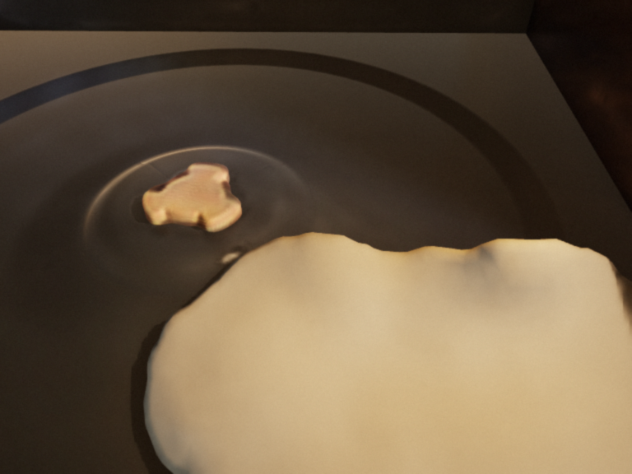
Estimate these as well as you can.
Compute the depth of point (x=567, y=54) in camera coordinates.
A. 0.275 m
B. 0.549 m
A
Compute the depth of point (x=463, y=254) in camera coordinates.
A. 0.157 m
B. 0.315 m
A
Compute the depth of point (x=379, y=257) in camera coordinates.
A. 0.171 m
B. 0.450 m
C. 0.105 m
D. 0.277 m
A
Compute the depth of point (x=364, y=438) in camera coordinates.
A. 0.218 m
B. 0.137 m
B
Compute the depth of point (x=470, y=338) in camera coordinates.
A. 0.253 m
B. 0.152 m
B
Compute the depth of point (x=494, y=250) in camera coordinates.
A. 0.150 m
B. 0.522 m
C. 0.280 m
A
